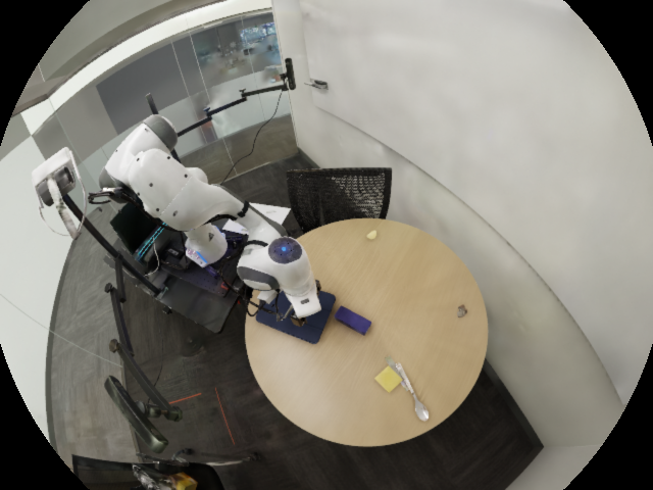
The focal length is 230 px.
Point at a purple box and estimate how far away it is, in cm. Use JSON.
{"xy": [345, 320], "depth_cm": 76.3}
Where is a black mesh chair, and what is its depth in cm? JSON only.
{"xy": [294, 191], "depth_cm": 105.7}
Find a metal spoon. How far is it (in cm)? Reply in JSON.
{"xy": [424, 413], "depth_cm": 55.4}
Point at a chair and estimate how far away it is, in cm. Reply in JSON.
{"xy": [212, 482], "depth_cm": 55.8}
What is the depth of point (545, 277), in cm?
60.9
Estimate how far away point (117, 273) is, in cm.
60.8
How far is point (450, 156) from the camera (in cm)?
86.2
